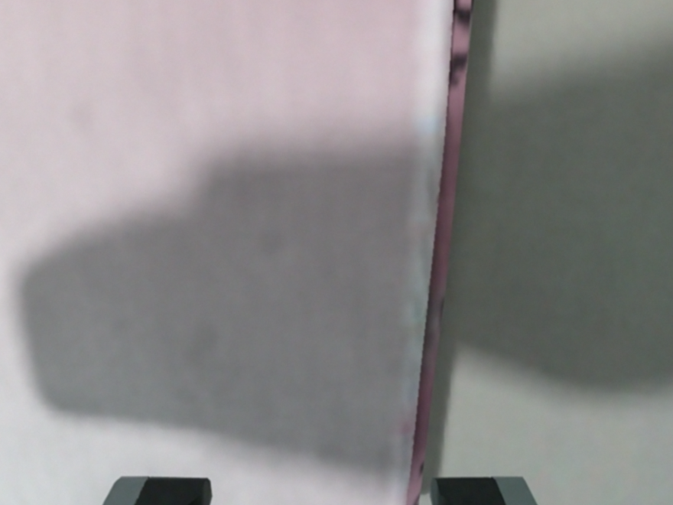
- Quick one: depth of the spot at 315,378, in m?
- Roughly 0.113 metres
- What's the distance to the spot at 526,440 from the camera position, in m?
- Roughly 0.167 metres
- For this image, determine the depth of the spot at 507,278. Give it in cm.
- Roughly 15.1 centimetres
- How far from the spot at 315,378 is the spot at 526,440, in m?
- Roughly 0.091 metres
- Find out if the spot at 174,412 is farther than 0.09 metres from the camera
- Yes
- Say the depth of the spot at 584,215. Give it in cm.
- Roughly 14.2 centimetres
